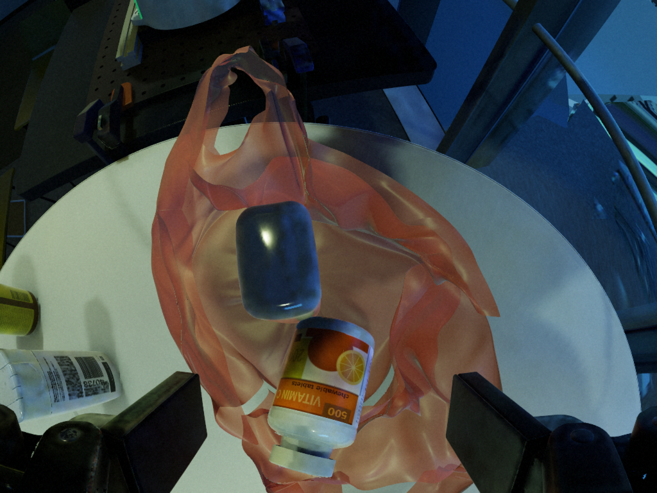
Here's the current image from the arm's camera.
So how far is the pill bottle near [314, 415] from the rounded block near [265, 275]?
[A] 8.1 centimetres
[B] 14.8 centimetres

[A] 8.1 centimetres

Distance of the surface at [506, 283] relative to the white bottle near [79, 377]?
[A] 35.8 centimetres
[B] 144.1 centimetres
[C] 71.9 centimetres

[A] 35.8 centimetres

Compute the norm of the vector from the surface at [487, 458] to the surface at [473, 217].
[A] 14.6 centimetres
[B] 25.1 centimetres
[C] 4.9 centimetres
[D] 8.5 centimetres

[B] 25.1 centimetres

